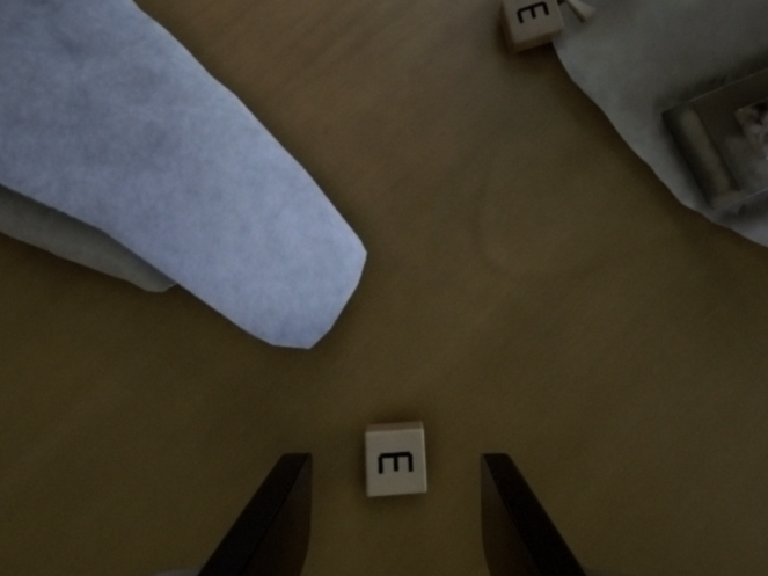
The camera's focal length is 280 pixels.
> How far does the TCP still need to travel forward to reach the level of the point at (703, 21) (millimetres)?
Looks like 22 millimeters.
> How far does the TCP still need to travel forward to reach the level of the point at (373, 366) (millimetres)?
Looks like 28 millimeters.
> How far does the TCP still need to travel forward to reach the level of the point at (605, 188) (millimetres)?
Looks like 29 millimeters.
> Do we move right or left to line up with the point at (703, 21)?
It's right for the point at (703, 21).
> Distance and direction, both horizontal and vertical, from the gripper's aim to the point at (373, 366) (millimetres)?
Shift it 8 millimeters to the left and 22 millimeters up.
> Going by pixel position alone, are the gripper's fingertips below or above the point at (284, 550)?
The gripper's fingertips appear above the point at (284, 550) in the image.
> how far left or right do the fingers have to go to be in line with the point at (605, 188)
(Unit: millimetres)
About 79 millimeters to the right, I think.
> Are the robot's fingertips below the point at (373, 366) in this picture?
Yes.
